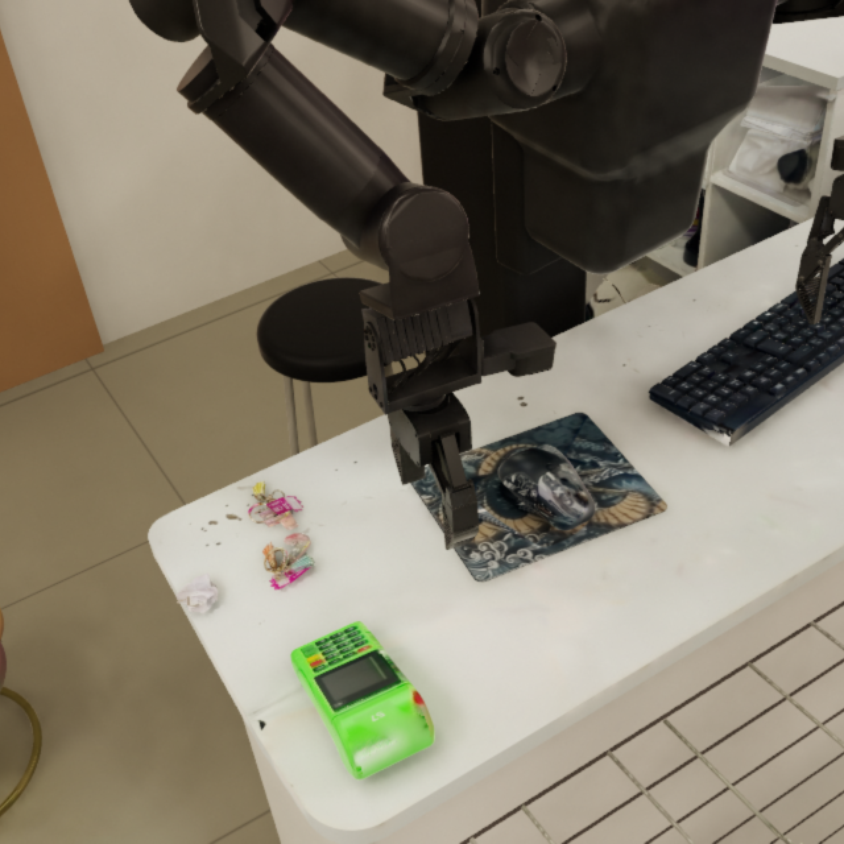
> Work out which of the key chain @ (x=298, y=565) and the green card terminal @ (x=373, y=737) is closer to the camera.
the green card terminal
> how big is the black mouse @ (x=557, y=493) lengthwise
110 mm
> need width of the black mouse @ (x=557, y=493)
66 mm
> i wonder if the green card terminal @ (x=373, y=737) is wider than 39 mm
yes
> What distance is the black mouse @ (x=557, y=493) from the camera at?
1114 mm
